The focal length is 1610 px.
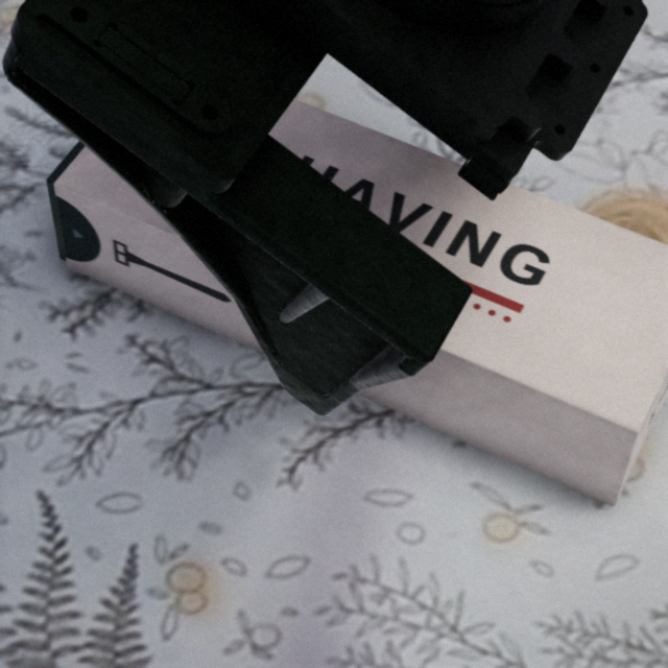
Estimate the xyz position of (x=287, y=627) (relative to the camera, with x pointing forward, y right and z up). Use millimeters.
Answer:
(377, -11, -69)

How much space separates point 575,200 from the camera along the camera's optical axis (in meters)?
0.459

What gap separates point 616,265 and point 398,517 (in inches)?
3.25

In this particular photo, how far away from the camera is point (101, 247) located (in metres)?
0.424

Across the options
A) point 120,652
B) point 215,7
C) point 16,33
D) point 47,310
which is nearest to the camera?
point 16,33

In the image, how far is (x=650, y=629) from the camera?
37.9 centimetres

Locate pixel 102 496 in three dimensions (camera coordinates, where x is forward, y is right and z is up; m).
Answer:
(0.397, -0.057, -0.040)

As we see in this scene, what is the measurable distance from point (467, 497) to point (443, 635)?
1.50 inches

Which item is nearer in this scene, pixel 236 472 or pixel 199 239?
pixel 199 239

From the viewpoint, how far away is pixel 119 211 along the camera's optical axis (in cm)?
40.7

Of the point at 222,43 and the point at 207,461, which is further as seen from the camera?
the point at 207,461

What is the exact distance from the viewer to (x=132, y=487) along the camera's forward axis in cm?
39.9

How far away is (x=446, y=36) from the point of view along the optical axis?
1.023ft

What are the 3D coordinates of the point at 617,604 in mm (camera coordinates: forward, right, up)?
(383, 67, -64)

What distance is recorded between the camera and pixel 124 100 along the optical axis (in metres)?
0.297

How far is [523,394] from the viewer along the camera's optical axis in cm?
38.2

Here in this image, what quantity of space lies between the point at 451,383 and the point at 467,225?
4.2 centimetres

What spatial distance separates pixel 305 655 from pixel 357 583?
0.074ft

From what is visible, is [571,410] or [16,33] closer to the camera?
[16,33]

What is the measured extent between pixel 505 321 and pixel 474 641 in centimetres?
7.6

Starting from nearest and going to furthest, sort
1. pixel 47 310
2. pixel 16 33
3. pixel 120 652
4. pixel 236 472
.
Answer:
pixel 16 33
pixel 120 652
pixel 236 472
pixel 47 310

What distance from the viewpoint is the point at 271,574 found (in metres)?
0.385

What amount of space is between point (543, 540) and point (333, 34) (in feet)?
0.481
